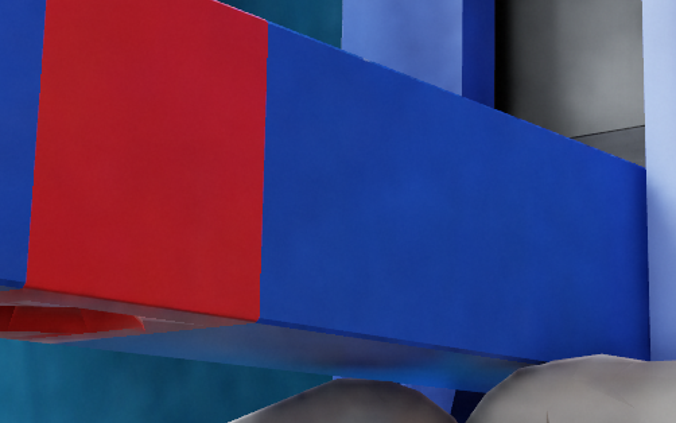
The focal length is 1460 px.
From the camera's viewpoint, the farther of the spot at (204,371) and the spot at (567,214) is the spot at (204,371).
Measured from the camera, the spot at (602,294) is 126 mm away.
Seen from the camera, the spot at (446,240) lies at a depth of 109 mm.
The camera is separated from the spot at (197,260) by 89 mm.
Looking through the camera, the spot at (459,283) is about 110 mm away.
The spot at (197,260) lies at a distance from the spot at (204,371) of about 123 mm.
